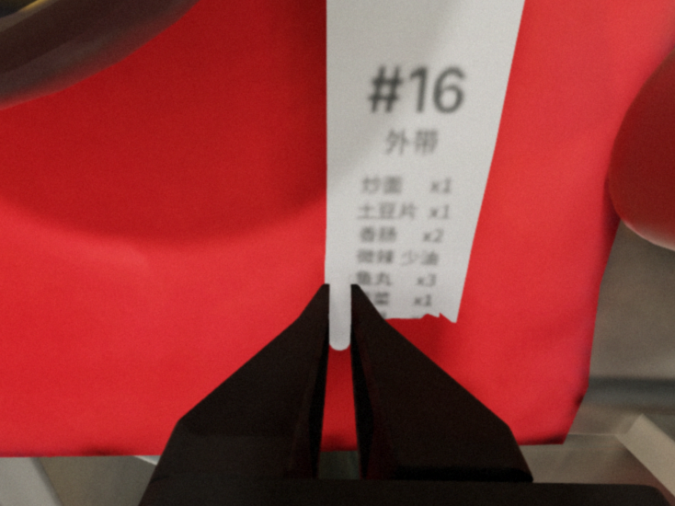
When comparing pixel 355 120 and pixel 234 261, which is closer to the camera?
pixel 355 120

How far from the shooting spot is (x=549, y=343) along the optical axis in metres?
0.13

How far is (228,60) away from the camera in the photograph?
8.7 centimetres

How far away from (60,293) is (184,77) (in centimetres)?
10.3

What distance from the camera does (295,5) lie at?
82mm

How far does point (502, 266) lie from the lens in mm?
117

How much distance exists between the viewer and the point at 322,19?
0.08 meters

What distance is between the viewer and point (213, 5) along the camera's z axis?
0.08 metres

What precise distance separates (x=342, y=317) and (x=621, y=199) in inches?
4.22

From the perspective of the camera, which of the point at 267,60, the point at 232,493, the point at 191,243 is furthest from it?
the point at 191,243

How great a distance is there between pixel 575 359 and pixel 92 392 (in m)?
0.22

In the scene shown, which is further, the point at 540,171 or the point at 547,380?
the point at 547,380

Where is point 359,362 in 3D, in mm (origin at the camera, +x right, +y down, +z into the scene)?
(8, 38, 100)

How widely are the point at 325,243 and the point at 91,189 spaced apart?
8.7 cm

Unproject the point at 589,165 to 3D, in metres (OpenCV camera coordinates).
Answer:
(0.090, -0.031, 0.102)

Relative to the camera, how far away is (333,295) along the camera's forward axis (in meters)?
0.11

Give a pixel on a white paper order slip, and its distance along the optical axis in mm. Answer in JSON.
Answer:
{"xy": [394, 124], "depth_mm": 93}

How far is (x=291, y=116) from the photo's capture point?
0.308ft
